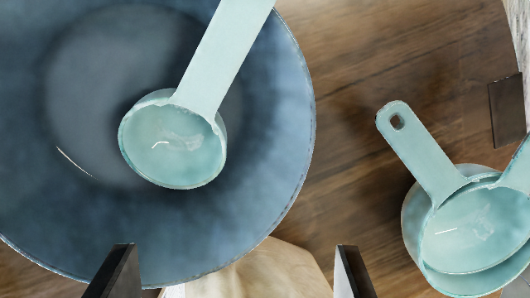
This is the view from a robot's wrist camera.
left/right distance from the fingertips to the large teal measuring cup at (439, 170)
Answer in cm. Tell me briefly. Answer: My estimate is 11.5 cm to the right.
how far the small teal measuring cup at (178, 159) from gripper fingers
Answer in cm. Tell me briefly. Answer: It measures 13.4 cm.
how far left right up down to get on point (311, 22)
Answer in cm. Tell me briefly. Answer: The move is 3.9 cm to the right and 7.2 cm up.
Is the pointing axis of your fingers within 4 cm of point (115, 240)? Answer yes or no. Answer: No
From the wrist camera, does point (459, 60) show up left or right of the gripper? Tell me briefly. Answer: Right.
